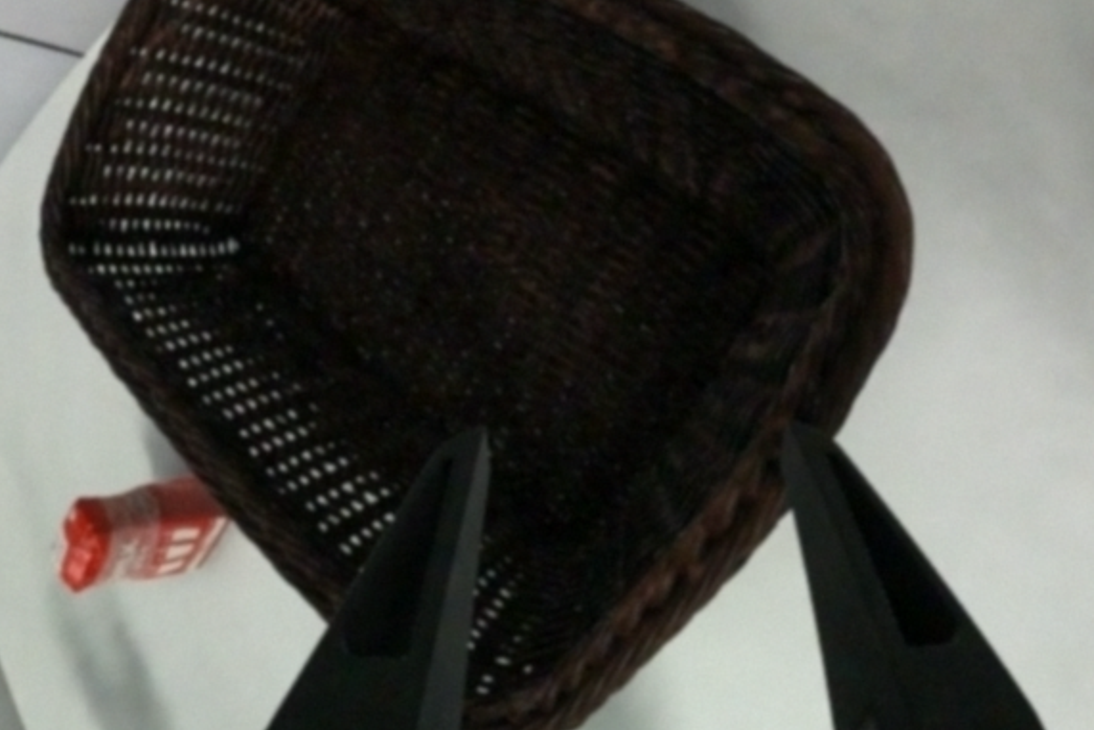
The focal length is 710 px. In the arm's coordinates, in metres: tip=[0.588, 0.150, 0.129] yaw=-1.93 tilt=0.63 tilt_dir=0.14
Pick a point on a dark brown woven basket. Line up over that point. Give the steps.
Dark brown woven basket: at (589, 75)
Where the gripper would land: (711, 420)
Error right in the image ≈ -0.031 m
Error up in the image ≈ 0.103 m
Image right, in the arm's axes = (cos(yaw), sin(yaw)) = (cos(-1.93), sin(-1.93)) = (-0.352, -0.936)
Image up, in the arm's axes = (-sin(yaw), cos(yaw)) = (0.936, -0.352)
Move = error right × image right + error up × image up = -0.031 × (-0.352, -0.936) + 0.103 × (0.936, -0.352) = (0.107, -0.007) m
Goal = tip + move = (0.588, 0.150) + (0.107, -0.007) = (0.695, 0.143) m
Length of the move = √(0.107² + (-0.007)²) = 0.107 m
Lined up already (within 0.02 m)? 0.107 ≥ 0.02, so no
